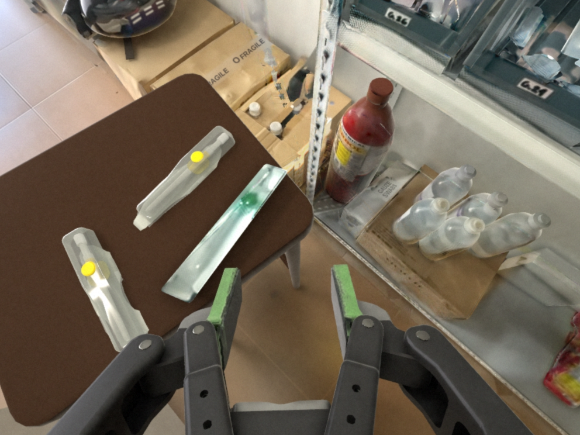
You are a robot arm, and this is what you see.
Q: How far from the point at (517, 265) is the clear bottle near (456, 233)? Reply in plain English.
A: About 355 millimeters, straight-line.
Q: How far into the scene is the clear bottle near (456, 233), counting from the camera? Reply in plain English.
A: Roughly 608 millimeters from the viewpoint.
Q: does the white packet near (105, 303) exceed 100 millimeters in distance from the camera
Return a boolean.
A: true
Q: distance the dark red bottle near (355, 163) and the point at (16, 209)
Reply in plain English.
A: Straight line: 633 millimeters.
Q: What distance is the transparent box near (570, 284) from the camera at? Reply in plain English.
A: 724 millimeters, roughly.
